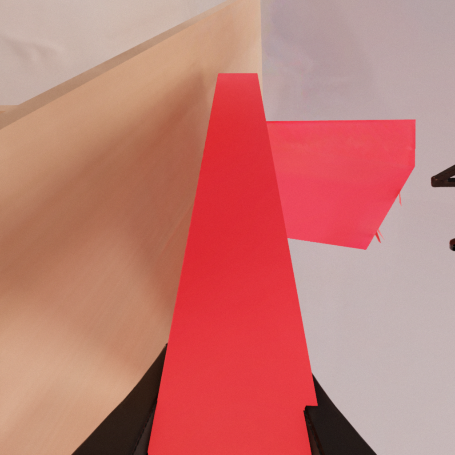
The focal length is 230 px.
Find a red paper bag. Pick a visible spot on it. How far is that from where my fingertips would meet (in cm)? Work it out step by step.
Where the fingertips would meet: at (230, 343), depth ≈ 9.5 cm
Red paper bag: at (317, 160), depth ≈ 46.8 cm
Ahead = object depth − fingertip depth = 46.8 − 9.5 = 37.3 cm
Right of the fingertips ≈ 18.2 cm
Down from the fingertips ≈ -18.5 cm
Distance = √(ahead² + right² + down²) = √(37.3² + 18.2² + (-18.5)²) = 45.4 cm
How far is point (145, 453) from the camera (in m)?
0.053
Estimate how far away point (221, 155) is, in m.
0.138
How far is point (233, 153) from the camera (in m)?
0.139
